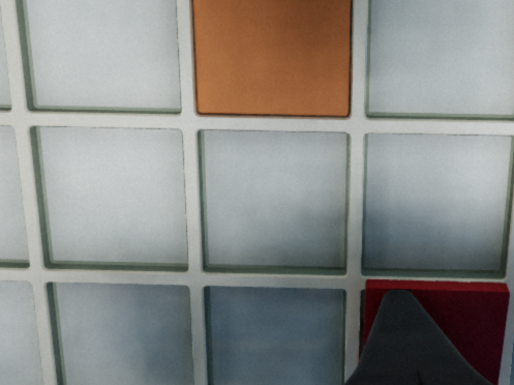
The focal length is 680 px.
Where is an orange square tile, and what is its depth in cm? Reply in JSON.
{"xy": [267, 8], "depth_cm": 11.1}
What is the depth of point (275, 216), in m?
0.124
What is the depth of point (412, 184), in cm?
12.2
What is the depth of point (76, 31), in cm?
11.5
